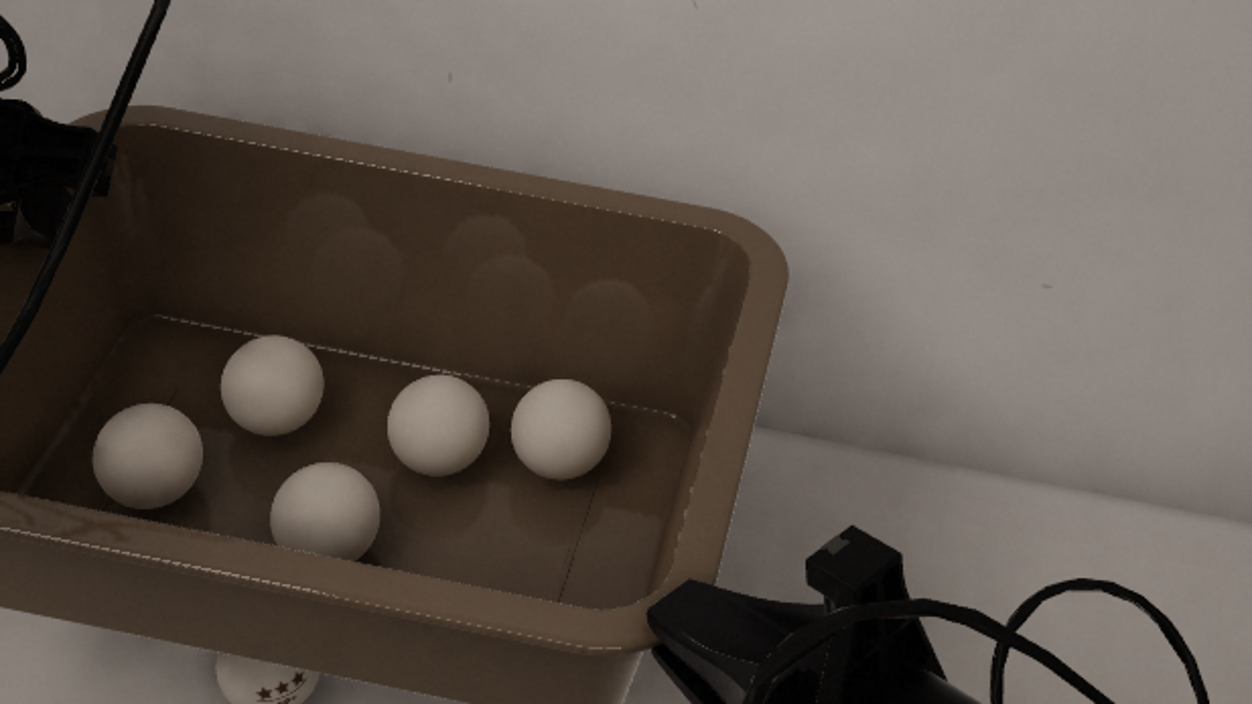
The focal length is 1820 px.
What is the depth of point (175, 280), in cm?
79.0
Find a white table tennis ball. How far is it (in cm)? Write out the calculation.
Pixel: (268, 382)
Edges: (225, 409), (318, 362)
Span in the image = sqrt((318 - 225)**2 + (409 - 362)**2) = 104 px
Actual span ~ 4.0 cm
Depth = focal length * actual span / span in the image = 1820 * 4.0 / 104 = 70.0 cm
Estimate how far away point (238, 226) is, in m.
0.775
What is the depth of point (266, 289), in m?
0.786
